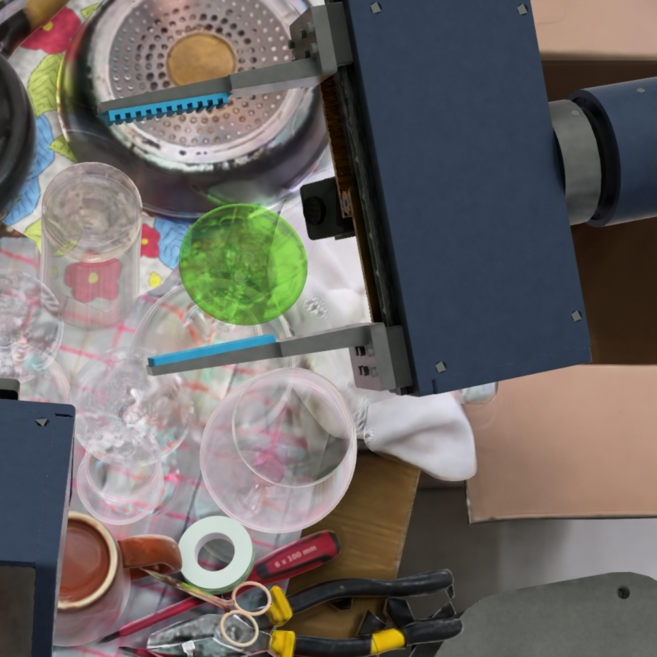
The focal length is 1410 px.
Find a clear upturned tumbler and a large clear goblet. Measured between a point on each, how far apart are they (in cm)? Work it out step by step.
Clear upturned tumbler: pixel (89, 213), depth ≈ 87.2 cm
Large clear goblet: pixel (278, 471), depth ≈ 85.1 cm
Offset across the image ≈ 19.5 cm
Depth offset = 87.2 - 85.1 = 2.1 cm
Distance = √(offset across the image² + depth offset²) = √(19.5² + 2.1²) = 19.6 cm
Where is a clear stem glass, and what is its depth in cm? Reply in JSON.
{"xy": [126, 479], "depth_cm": 85.1}
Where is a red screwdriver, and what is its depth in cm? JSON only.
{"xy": [309, 556], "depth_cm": 93.2}
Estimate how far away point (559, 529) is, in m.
1.758
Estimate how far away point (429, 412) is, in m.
0.946
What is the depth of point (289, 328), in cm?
100.4
